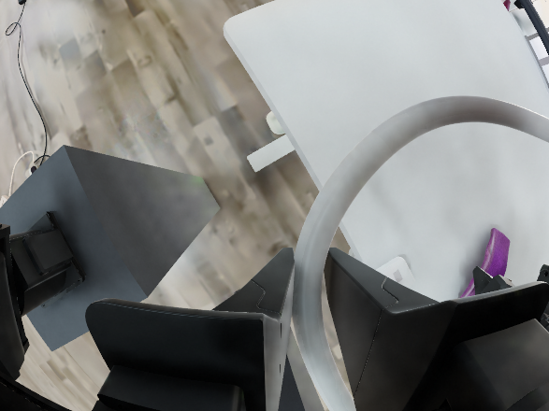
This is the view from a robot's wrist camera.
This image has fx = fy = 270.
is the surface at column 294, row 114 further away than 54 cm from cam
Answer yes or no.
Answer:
No
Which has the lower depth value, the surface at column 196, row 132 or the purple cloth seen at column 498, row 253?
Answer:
purple cloth seen at column 498, row 253
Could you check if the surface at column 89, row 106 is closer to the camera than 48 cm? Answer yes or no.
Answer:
No
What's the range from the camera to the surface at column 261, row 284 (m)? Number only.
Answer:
0.069
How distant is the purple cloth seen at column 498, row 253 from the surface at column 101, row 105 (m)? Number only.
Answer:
1.346
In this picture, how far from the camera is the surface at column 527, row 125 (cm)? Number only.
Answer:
7.1
